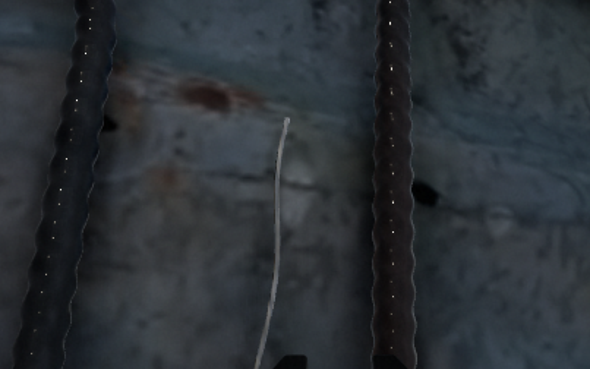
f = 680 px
### Would you say the brown rebar at (x=391, y=88) sits under 50 cm away from the camera? True or false?
True

### Based on this photo, what's the distance between the grey rebar at (x=62, y=221) and the brown rebar at (x=391, y=88)?
9.9 cm

### Depth estimate for the grey rebar at (x=62, y=221), please.
16.6 cm

### Give the depth of point (x=375, y=360) relative to the camera.
11.3 cm

### I'm wondering how far point (x=400, y=41) is from point (x=375, y=360).
12.1 cm

### distance point (x=30, y=321) and point (x=410, y=229)
9.7 cm

### Which of these two is further from the camera: point (x=30, y=321), point (x=82, y=8)?
Point (x=82, y=8)

